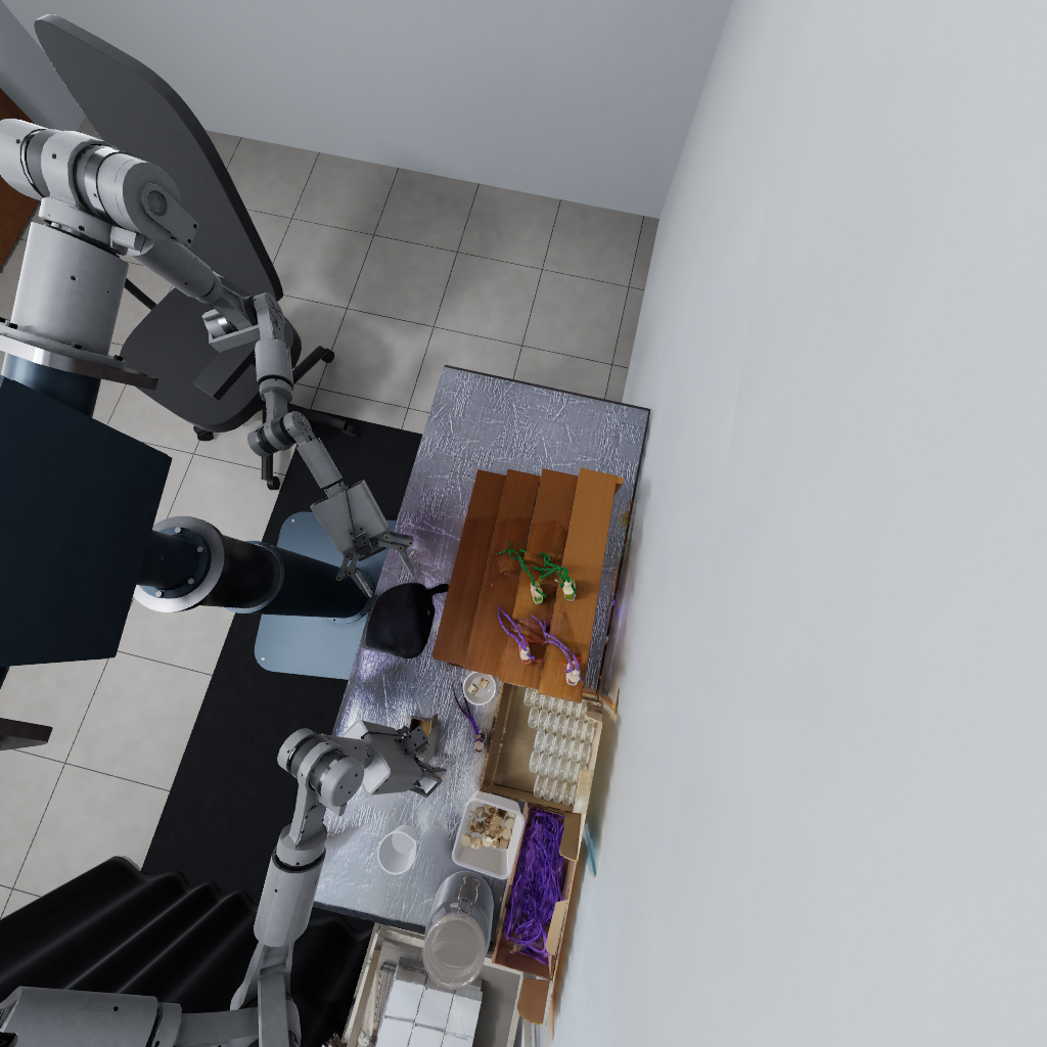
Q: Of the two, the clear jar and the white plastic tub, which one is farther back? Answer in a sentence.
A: Of the clear jar and the white plastic tub, the one with the larger depth is the white plastic tub.
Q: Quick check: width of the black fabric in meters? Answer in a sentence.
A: The width of the black fabric is about 0.133 meters.
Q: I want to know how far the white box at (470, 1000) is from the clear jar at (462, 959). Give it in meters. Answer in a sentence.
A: Measured point to point, the white box at (470, 1000) and the clear jar at (462, 959) are 0.310 meters apart.
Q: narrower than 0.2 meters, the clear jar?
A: yes
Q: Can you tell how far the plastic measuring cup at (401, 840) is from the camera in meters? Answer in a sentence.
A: The range from the camera to the plastic measuring cup at (401, 840) is 0.930 meters.
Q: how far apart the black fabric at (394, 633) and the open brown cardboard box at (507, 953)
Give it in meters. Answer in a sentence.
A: The distance from the black fabric at (394, 633) to the open brown cardboard box at (507, 953) is 0.639 meters.
